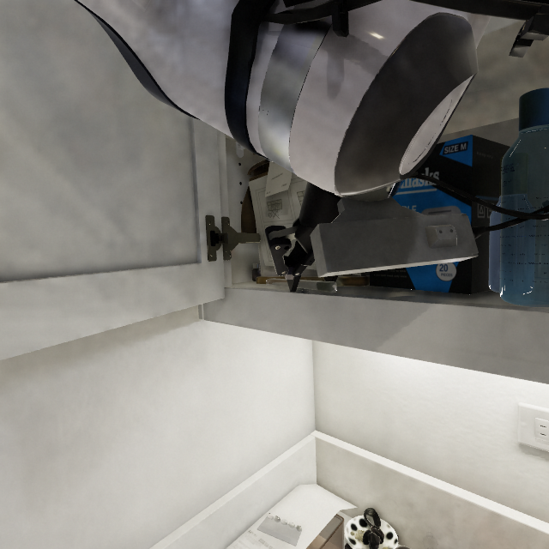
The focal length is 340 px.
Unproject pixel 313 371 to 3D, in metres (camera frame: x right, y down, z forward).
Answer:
(0.092, 0.230, 0.815)

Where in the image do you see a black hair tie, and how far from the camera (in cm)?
(369,539), 64.0 cm

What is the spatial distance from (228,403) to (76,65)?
0.534 meters

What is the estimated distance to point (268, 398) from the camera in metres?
0.704

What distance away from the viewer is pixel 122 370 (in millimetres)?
480

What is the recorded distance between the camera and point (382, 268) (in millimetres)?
264

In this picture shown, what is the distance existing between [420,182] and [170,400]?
0.467 meters

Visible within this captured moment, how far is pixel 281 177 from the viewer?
49.6 cm

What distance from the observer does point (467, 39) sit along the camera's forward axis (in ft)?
0.518

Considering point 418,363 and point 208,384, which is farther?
point 418,363

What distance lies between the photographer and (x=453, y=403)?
610 millimetres

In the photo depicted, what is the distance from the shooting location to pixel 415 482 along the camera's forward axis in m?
0.646

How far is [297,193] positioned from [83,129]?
0.908 ft

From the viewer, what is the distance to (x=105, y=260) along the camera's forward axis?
1.113 feet

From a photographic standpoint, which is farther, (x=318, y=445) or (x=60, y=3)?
(x=318, y=445)

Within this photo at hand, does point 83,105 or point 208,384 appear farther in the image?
point 208,384

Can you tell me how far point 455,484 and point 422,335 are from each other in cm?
46.7

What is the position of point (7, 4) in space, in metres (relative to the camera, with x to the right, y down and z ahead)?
(-0.201, -0.203, 0.260)
